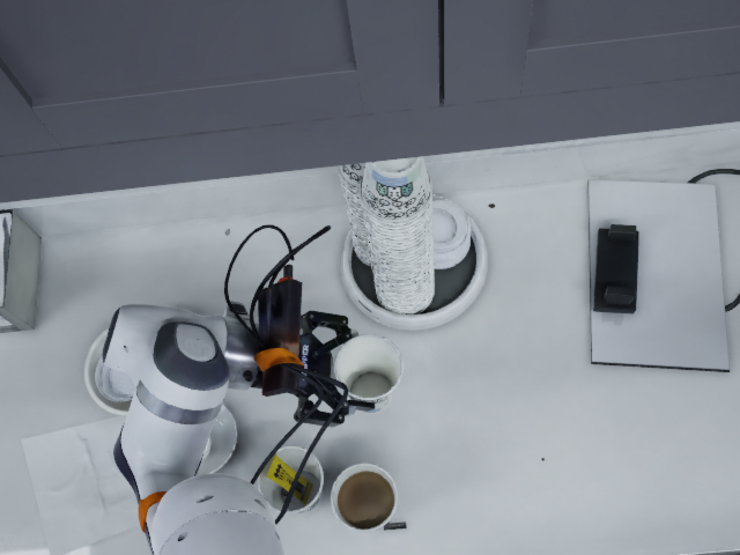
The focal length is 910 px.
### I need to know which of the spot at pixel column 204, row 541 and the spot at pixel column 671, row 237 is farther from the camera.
Farther: the spot at pixel column 671, row 237

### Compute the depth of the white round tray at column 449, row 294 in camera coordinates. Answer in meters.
Depth: 1.40 metres.

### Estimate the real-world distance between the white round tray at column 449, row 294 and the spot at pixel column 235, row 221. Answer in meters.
Looks like 0.37 metres.

